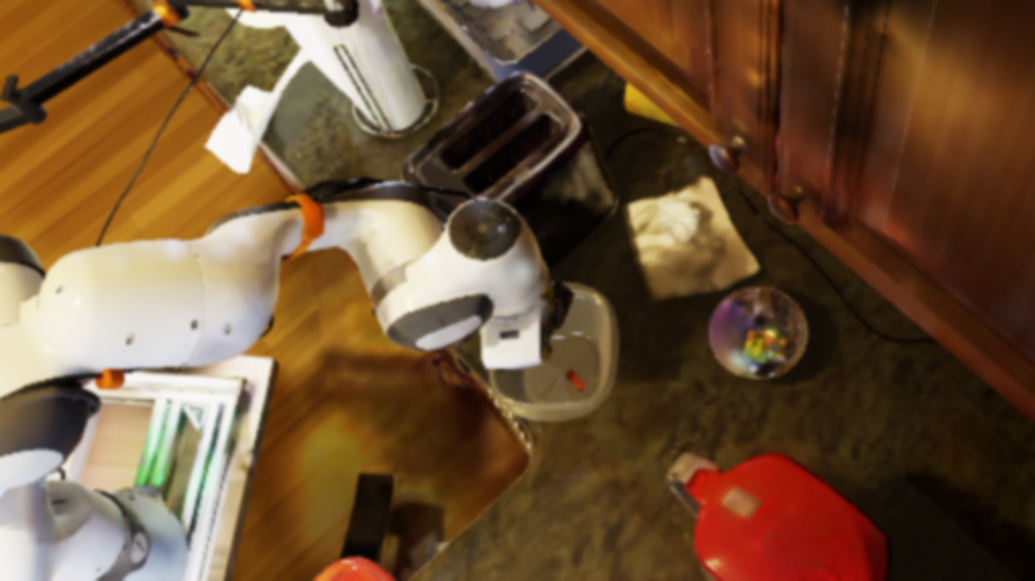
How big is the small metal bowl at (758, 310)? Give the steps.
Physical size ≈ 12.2 cm
Edge pixels: (709, 334), (808, 334)
Size in pixels = 808 − 709 = 99 px
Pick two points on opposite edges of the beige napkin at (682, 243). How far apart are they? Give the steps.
Physical size ≈ 13.9 cm
Edge pixels: (635, 263), (732, 224)
Size in pixels = √((732 − 635)² + (263 − 224)²) = 105 px
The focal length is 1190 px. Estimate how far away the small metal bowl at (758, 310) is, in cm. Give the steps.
Depth = focal length × physical size / size in pixels = 1190 × 12.2 / 99 = 146.6 cm
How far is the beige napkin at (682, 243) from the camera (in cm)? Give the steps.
Depth = focal length × physical size / size in pixels = 1190 × 13.9 / 105 = 157.5 cm
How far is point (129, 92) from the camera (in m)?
2.920
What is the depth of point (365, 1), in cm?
148.2
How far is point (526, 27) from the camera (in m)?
1.590
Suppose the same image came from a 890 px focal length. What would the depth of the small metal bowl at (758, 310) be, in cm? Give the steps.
Depth = focal length × physical size / size in pixels = 890 × 12.2 / 99 = 109.7 cm
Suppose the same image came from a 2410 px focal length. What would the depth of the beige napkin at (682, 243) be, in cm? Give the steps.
Depth = focal length × physical size / size in pixels = 2410 × 13.9 / 105 = 319.0 cm
